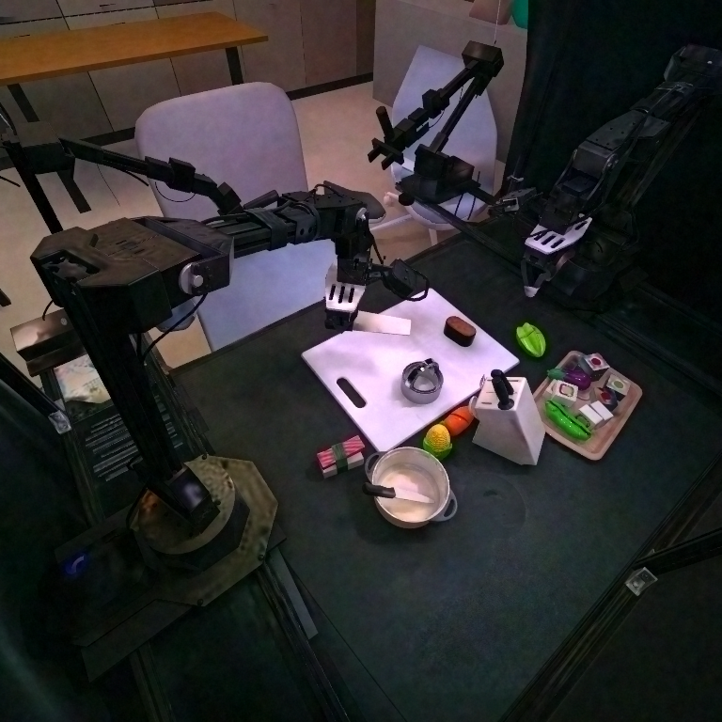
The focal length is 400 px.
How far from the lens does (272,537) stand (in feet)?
1.888

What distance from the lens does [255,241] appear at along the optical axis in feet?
1.299

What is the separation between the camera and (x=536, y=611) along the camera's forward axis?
545mm

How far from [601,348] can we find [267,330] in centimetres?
71.9

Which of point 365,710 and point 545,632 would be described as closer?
point 365,710

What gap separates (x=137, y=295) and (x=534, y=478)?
0.640 metres

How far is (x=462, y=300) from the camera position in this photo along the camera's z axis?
0.934 meters

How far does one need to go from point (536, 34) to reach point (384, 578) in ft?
4.083

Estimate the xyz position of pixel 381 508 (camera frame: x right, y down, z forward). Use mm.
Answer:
(29, 214, 577)

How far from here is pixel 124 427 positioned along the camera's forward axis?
0.711 m

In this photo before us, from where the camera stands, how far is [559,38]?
0.855m

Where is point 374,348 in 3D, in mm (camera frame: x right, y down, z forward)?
(29, -27, 828)

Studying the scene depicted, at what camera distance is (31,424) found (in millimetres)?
668

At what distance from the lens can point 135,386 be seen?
0.347 meters

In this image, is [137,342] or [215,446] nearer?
[137,342]

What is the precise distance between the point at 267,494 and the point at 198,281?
40.6cm

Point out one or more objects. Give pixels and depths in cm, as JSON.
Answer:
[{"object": "toy cleaver", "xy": [377, 321], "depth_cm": 73.0}, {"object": "white knife holder", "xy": [525, 425], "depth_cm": 61.6}]

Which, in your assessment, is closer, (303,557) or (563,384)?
(303,557)
